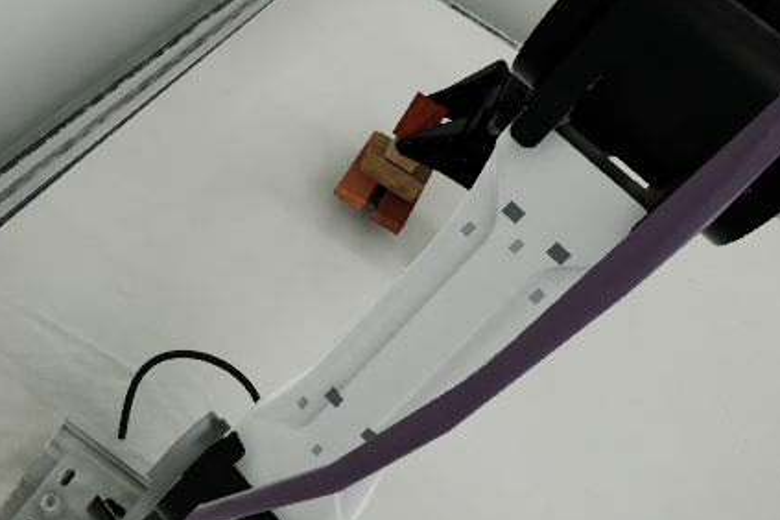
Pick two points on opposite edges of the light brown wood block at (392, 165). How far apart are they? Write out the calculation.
True size ≈ 5.8 cm
Endpoints: (369, 150), (424, 186)
Size in the image = √((424 - 369)² + (186 - 150)²) = 66 px
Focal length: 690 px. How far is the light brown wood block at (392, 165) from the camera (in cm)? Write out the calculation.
Distance from the camera = focal length · true size / size in the image = 690 · 5.8 / 66 = 60.6 cm
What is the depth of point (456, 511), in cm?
51.6
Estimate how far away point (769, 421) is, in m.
0.675
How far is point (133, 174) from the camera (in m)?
0.605
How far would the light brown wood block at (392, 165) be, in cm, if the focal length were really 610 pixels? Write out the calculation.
Distance from the camera = focal length · true size / size in the image = 610 · 5.8 / 66 = 53.6 cm
